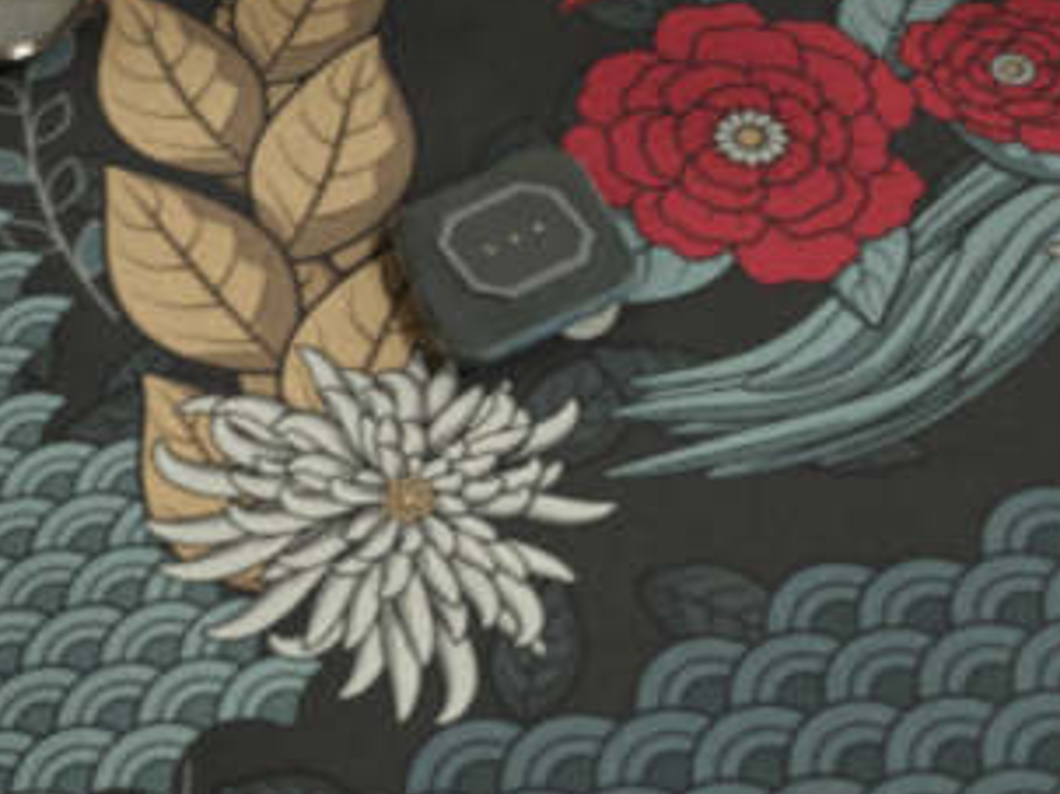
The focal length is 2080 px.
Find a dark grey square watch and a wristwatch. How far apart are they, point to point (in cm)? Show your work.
Dark grey square watch: at (516, 278), depth ≈ 37.8 cm
Wristwatch: at (26, 5), depth ≈ 41.0 cm
Gap across the image ≈ 10.8 cm
Depth gap = 41.0 − 37.8 = 3.2 cm
Distance = √(gap across the image² + depth gap²) = √(10.8² + 3.2²) = 11.3 cm
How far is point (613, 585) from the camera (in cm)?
34.6
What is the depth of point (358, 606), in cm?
34.7
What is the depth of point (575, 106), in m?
0.41
